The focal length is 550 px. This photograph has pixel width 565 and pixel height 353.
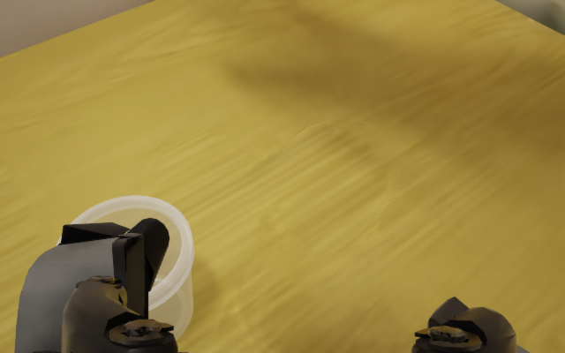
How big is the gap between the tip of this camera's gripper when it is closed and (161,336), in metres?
0.09

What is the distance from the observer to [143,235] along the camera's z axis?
0.14m

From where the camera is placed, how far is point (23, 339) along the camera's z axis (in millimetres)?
107

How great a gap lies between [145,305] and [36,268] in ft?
0.11

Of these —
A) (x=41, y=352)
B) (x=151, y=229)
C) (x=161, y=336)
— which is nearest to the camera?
(x=161, y=336)

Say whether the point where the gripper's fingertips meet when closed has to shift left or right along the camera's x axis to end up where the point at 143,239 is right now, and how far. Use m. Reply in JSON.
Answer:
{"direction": "left", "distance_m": 0.037}

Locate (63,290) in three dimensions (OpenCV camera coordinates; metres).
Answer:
(-0.044, 0.023, 0.110)

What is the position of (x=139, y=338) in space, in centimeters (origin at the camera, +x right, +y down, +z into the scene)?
(-1.9, 2.1, 7.2)

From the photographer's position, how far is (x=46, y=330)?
108 millimetres

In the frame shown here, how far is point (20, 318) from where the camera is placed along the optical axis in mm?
107

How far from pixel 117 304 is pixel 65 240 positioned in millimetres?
43

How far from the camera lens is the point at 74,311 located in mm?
85

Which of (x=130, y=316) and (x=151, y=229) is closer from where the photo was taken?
(x=130, y=316)

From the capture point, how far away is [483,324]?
3.12 inches

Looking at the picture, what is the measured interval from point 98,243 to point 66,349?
40mm

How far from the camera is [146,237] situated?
13.6cm

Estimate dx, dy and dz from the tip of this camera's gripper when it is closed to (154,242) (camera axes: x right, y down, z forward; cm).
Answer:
(-3.6, -2.7, -2.3)

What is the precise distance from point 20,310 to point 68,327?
0.03 meters

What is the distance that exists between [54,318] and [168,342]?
0.05 meters

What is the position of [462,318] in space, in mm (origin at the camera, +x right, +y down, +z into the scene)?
(26, 21, 81)

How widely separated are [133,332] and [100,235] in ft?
0.19

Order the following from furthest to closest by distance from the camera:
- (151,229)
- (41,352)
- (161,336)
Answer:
1. (151,229)
2. (41,352)
3. (161,336)

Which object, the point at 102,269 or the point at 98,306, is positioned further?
the point at 102,269

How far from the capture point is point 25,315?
10.7cm

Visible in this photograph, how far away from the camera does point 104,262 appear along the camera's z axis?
115 mm

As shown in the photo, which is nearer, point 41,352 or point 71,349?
point 71,349
